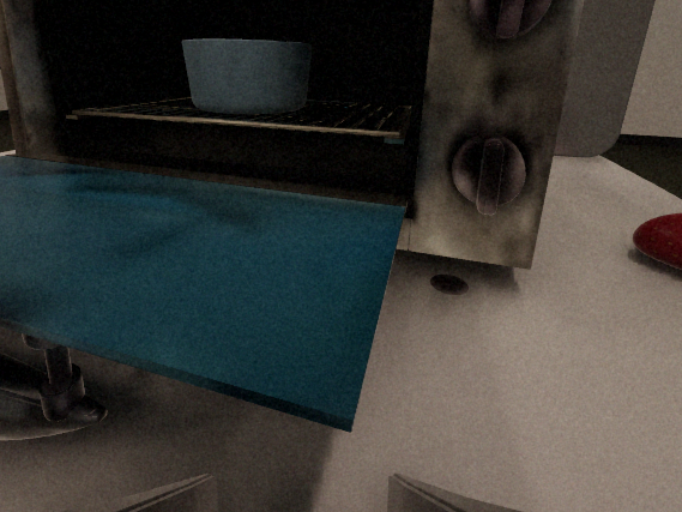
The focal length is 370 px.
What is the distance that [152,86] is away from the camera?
0.346m

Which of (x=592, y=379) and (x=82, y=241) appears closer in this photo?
(x=82, y=241)

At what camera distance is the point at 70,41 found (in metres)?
0.252

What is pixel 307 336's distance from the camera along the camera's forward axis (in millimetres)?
85

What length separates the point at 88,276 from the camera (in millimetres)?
99

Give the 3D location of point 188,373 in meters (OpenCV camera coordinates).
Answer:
(-0.029, 0.020, 0.072)

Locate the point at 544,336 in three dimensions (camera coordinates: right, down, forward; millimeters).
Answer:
(91, 31, 185)

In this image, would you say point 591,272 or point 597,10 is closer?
point 591,272

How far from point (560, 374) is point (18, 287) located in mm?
187

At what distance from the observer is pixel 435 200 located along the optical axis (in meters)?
0.203

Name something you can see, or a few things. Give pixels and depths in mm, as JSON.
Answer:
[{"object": "blue container", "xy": [266, 85], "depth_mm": 259}, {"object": "oven rack", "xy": [124, 110], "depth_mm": 279}]

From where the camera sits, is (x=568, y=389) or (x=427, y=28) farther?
(x=427, y=28)

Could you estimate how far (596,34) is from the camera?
43.1cm

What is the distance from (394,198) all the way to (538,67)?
93 mm

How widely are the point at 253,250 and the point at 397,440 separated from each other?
7.8 cm

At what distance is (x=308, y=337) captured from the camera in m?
0.085

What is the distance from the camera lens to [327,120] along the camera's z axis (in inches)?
16.26

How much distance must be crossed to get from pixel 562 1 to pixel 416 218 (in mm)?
122
